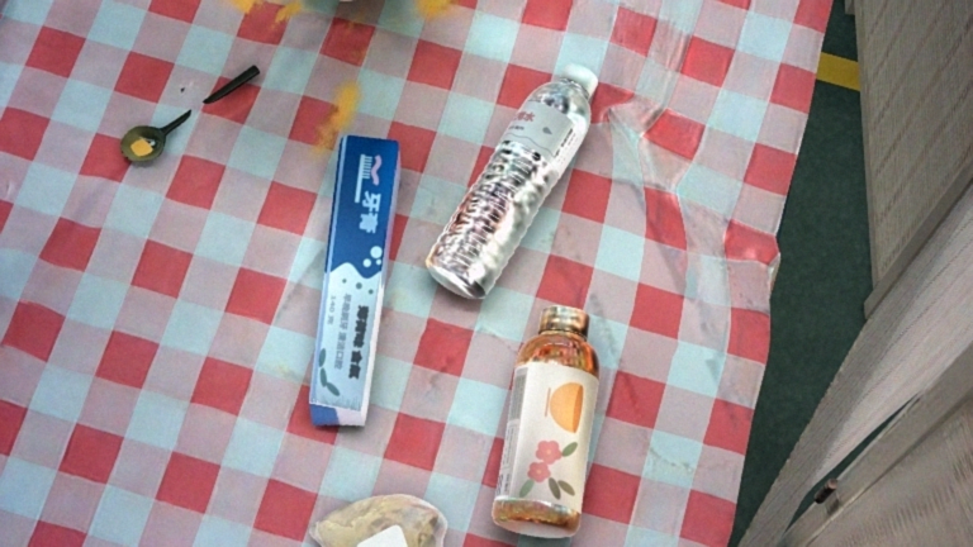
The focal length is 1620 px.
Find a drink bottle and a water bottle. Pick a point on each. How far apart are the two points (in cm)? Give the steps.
Drink bottle: pixel (528, 477), depth: about 119.2 cm
Water bottle: pixel (566, 114), depth: about 129.9 cm
Offset across the image: about 27.9 cm
Depth offset = 129.9 - 119.2 = 10.7 cm
Distance = sqrt(offset across the image^2 + depth offset^2) = sqrt(27.9^2 + 10.7^2) = 29.9 cm
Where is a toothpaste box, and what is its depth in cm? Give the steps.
Position in the image: (370, 182)
Opposite edges: (338, 423), (372, 138)
Apparent size = sqrt((372 - 338)^2 + (423 - 138)^2) = 287 px
Physical size: about 23.1 cm
Depth = focal length * physical size / apparent size = 1620 * 23.1 / 287 = 130.4 cm
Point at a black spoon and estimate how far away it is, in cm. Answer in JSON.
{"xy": [139, 147], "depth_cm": 134.3}
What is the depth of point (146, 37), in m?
1.381
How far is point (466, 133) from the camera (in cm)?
135.4
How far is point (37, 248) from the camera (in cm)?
131.0
